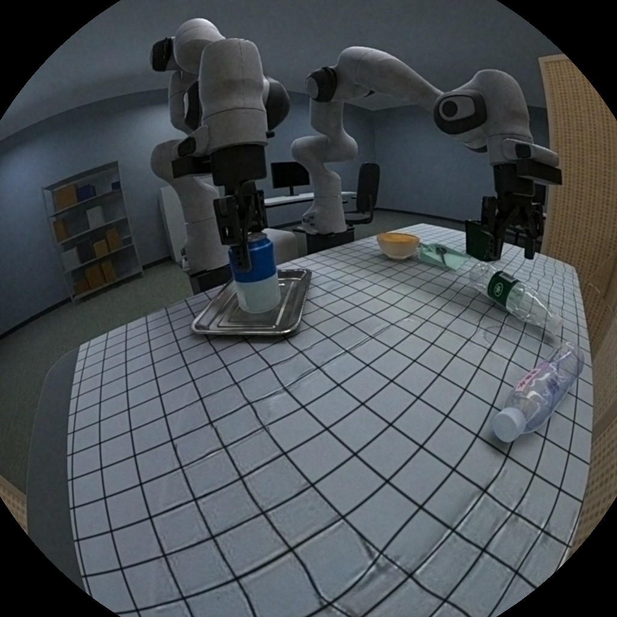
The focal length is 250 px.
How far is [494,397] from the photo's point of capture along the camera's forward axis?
21.6 centimetres

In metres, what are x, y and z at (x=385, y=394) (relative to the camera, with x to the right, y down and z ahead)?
(0.084, 0.094, 0.251)

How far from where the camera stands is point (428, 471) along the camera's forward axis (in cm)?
16.5

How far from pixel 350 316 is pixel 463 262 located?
1.409ft

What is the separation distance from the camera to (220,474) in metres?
0.179

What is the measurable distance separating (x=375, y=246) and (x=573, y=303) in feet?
2.003

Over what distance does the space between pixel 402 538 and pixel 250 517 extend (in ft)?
0.385

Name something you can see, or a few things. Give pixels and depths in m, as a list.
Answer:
- green dustpan [426,250]: 0.663 m
- clear bottle [519,295]: 0.318 m
- bowl [404,249]: 0.578 m

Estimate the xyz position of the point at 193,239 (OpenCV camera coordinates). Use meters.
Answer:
(-0.320, -0.192, 0.625)

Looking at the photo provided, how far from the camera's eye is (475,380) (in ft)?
0.805

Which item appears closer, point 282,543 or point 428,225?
point 282,543

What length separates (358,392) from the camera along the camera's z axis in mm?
259

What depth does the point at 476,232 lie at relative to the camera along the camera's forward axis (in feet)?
1.923

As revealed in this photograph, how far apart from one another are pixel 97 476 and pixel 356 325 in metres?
0.400

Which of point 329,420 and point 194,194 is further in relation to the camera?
point 194,194

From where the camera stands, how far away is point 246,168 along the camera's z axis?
0.265 m

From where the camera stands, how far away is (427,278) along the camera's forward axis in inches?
20.10

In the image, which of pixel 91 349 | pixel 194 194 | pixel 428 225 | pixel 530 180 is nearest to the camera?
pixel 530 180
